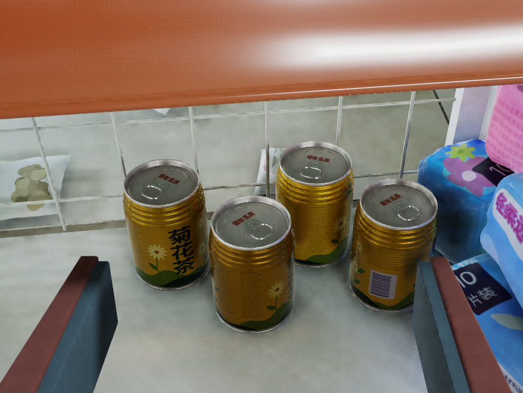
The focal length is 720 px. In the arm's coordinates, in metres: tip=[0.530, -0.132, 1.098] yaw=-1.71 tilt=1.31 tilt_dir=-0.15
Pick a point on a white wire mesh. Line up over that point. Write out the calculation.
White wire mesh: at (97, 124)
Going straight down, the gripper lands: below the picture
Error right in the picture ≈ -0.147 m
Error up in the picture ≈ 0.336 m
Picture right, in the arm's axes = (cos(yaw), sin(yaw)) = (cos(-1.71), sin(-1.71)) = (-0.139, -0.990)
Picture up, in the arm's axes = (-sin(yaw), cos(yaw)) = (0.990, -0.139)
Move = error right × picture right + error up × picture up = -0.147 × (-0.139, -0.990) + 0.336 × (0.990, -0.139) = (0.353, 0.099) m
Target = tip + move = (0.530, -0.132) + (0.353, 0.099) = (0.883, -0.033) m
Length of the move = √(0.353² + 0.099²) = 0.367 m
Lined up to begin with (within 0.02 m)? 0.367 ≥ 0.02, so no
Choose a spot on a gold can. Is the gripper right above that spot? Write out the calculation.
Gold can: at (313, 201)
Going straight down, the gripper lands: below the picture
Error right in the picture ≈ 0.026 m
Error up in the picture ≈ 0.280 m
Picture right, in the arm's axes = (cos(yaw), sin(yaw)) = (cos(-1.71), sin(-1.71)) = (-0.139, -0.990)
Picture up, in the arm's axes = (-sin(yaw), cos(yaw)) = (0.990, -0.139)
Move = error right × picture right + error up × picture up = 0.026 × (-0.139, -0.990) + 0.280 × (0.990, -0.139) = (0.274, -0.065) m
Target = tip + move = (0.530, -0.132) + (0.274, -0.065) = (0.804, -0.197) m
Length of the move = √(0.274² + (-0.065)²) = 0.282 m
Lined up (within 0.02 m)? 0.282 ≥ 0.02, so no
